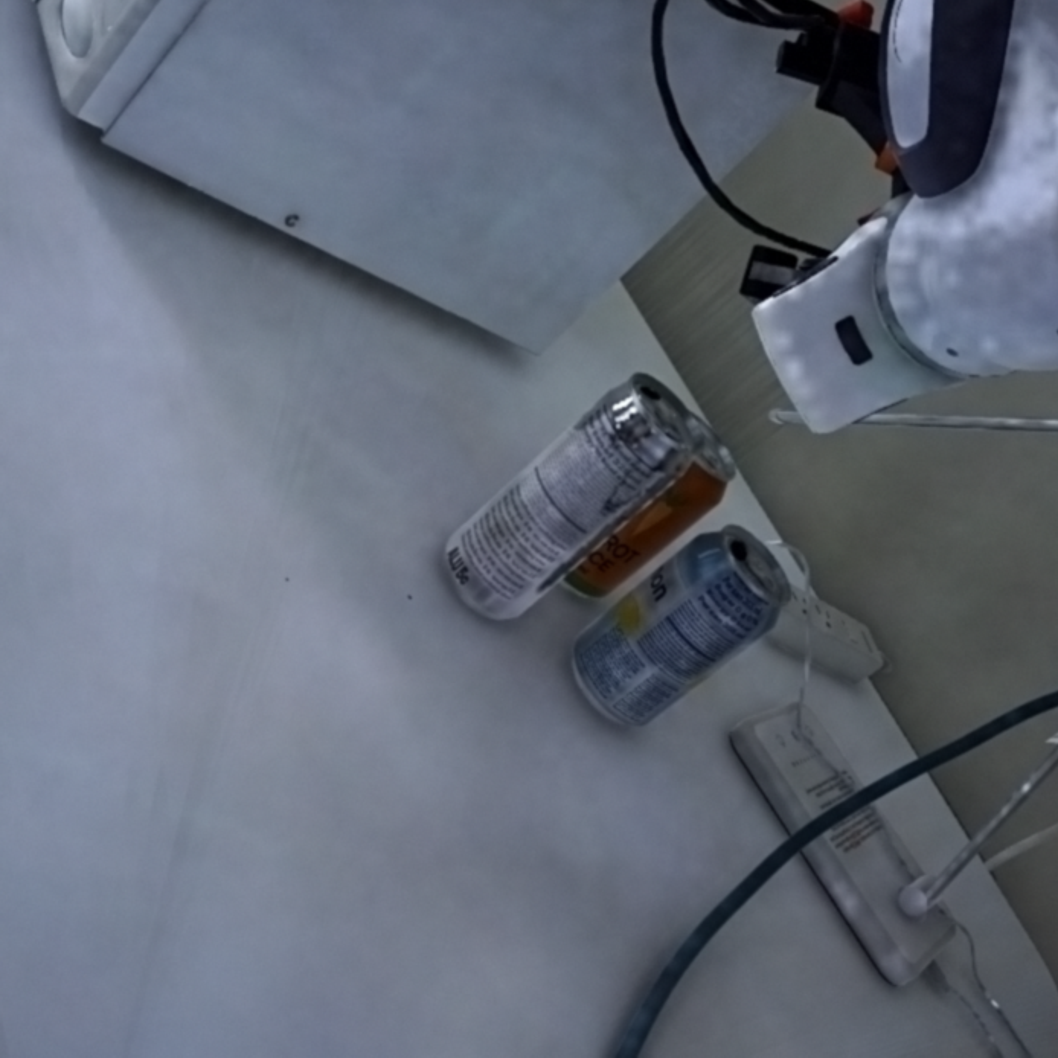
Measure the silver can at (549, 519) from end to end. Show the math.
Physical span ≈ 15.9 cm
Endpoints: (462, 600), (680, 401)
Apparent span = √((680 − 462)² + (600 − 401)²) = 295 px
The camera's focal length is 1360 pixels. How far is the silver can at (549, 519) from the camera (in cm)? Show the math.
Depth = focal length × physical span ÷ apparent span = 1360 × 15.9 ÷ 295 = 73.3 cm
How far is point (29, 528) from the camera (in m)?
0.549
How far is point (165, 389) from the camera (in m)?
0.674
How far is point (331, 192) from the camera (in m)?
0.829
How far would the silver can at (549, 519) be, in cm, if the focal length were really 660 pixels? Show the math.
Depth = focal length × physical span ÷ apparent span = 660 × 15.9 ÷ 295 = 35.6 cm
